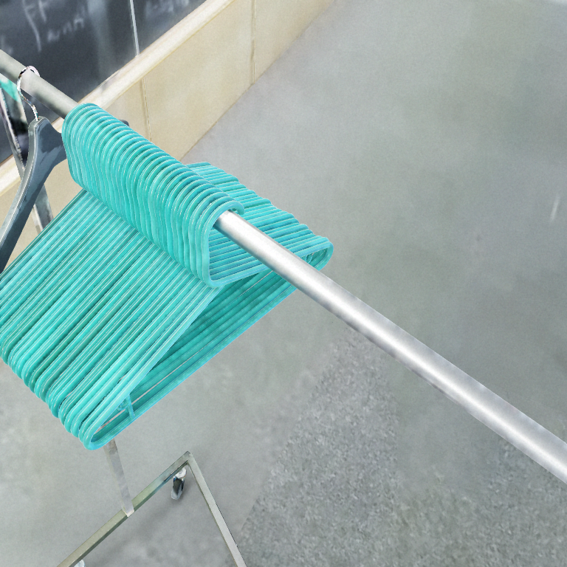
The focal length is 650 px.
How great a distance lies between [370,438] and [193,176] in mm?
1770

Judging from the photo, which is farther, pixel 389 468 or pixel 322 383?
pixel 322 383

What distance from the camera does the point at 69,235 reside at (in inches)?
31.42

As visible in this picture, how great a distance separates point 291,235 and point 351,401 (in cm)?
159.1

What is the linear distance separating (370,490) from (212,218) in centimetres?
171.8

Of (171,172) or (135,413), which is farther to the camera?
(135,413)

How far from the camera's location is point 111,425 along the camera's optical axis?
728mm

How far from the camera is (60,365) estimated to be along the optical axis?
0.724 metres

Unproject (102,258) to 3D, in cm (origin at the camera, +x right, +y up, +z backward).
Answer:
(-21.8, 3.0, -77.4)

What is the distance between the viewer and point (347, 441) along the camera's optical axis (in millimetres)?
2258

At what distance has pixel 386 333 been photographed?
1.839ft

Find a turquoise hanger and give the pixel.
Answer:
[12,290]

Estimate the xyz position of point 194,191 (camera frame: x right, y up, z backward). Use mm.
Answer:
(-91, 94, -660)

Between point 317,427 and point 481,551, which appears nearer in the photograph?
point 481,551

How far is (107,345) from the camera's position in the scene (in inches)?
28.34

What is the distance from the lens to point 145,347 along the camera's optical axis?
0.711 m

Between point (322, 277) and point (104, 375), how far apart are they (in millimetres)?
275

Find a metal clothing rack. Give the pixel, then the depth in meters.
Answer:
(287, 264), 0.610 meters

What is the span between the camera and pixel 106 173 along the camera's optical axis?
72.3cm
